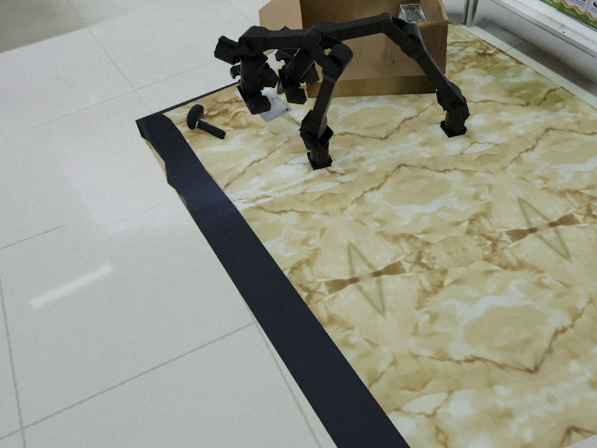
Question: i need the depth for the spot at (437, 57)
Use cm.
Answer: The z-distance from the camera to the spot at (437, 57) is 167 cm.

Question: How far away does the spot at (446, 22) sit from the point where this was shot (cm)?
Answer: From the viewpoint of this photo, the spot at (446, 22) is 162 cm away.

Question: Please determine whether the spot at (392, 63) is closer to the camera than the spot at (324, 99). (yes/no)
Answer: No

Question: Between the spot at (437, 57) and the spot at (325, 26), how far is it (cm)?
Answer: The segment joining the spot at (325, 26) and the spot at (437, 57) has a length of 44 cm.

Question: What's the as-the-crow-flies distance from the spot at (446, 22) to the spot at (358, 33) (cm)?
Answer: The spot at (446, 22) and the spot at (358, 33) sit about 37 cm from each other.

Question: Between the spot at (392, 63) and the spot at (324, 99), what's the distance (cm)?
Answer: The real-world distance between the spot at (392, 63) and the spot at (324, 99) is approximately 40 cm.

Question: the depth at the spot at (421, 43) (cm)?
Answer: The image puts the spot at (421, 43) at a depth of 143 cm.

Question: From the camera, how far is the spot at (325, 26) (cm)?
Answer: Seen from the camera, the spot at (325, 26) lies at a depth of 144 cm.

